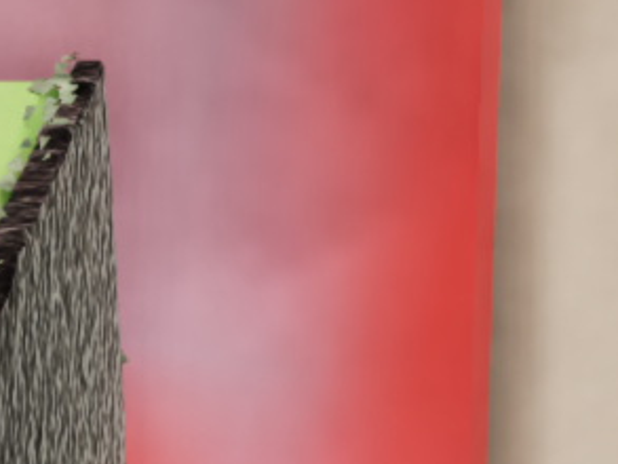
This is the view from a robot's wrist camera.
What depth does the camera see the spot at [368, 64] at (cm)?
Approx. 11.0 centimetres
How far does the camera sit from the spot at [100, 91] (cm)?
Approx. 9.3 centimetres
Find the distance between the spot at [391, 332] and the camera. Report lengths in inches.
Approx. 4.6 inches
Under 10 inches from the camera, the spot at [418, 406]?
Yes
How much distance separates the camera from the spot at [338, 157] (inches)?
Approx. 4.4 inches
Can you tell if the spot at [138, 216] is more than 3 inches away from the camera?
Yes
